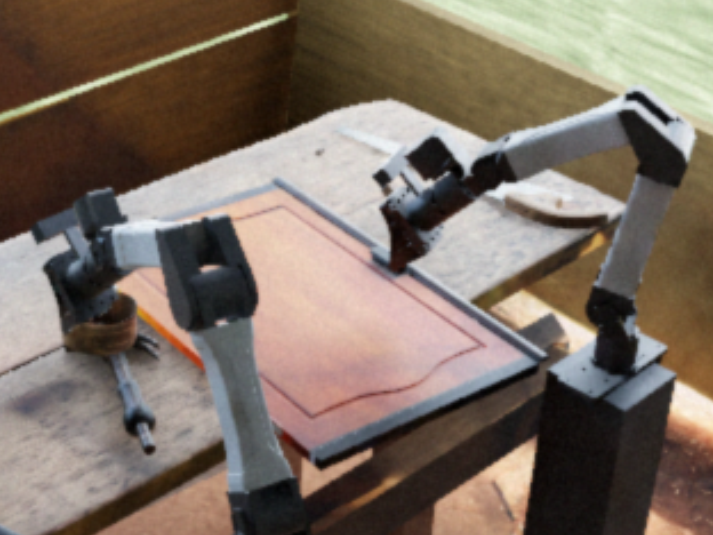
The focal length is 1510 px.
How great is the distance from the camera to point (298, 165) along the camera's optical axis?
2.82 meters

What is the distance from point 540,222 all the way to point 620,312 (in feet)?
1.61

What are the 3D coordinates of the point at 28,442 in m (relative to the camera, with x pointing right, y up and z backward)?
(-0.448, -0.238, -2.069)

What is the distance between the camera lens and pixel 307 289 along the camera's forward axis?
2.42 m

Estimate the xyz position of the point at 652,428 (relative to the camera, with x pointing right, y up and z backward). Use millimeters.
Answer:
(450, -244, -2333)

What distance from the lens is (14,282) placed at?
240.9 cm

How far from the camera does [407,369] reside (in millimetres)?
2247

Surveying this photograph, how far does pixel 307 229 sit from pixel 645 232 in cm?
65.2

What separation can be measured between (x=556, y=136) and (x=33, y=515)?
87.7cm

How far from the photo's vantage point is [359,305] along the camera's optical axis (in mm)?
2388

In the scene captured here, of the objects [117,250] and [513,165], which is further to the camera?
[513,165]

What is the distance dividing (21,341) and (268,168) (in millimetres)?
704

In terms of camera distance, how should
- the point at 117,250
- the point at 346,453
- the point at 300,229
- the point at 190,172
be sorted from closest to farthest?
the point at 117,250, the point at 346,453, the point at 300,229, the point at 190,172

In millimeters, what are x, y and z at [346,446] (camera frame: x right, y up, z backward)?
(-14, -244, -2077)

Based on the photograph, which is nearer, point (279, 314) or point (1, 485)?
point (1, 485)

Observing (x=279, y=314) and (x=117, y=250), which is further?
(x=279, y=314)

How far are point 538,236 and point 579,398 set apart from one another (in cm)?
46.6

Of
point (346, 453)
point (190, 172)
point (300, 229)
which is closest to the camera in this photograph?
point (346, 453)

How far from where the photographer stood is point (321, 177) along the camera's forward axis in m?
2.79

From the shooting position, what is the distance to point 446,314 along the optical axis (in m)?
2.38

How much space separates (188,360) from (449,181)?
0.47m

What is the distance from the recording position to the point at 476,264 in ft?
8.40

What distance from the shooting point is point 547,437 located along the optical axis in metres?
2.36
